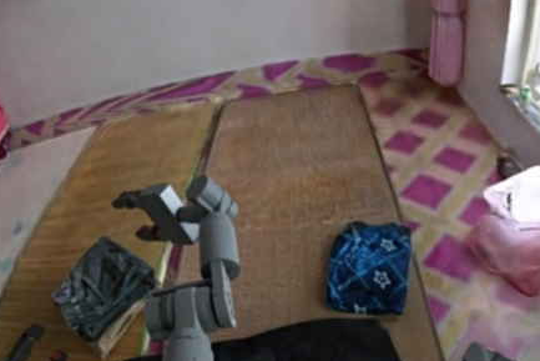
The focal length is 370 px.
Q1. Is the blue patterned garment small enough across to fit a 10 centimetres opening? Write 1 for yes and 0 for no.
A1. 0

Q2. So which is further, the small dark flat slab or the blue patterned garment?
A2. The blue patterned garment.

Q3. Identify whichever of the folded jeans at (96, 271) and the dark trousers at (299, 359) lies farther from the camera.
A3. The folded jeans.

